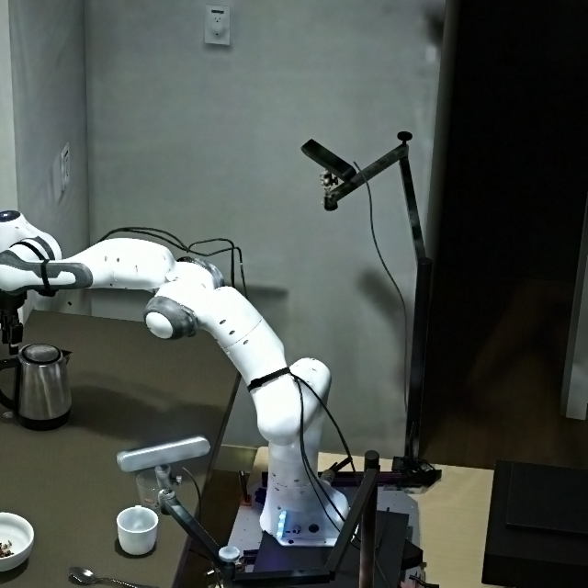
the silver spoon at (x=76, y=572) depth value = 3.98 meters
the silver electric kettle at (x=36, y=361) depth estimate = 4.37 meters
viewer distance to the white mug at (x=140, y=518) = 4.10 meters
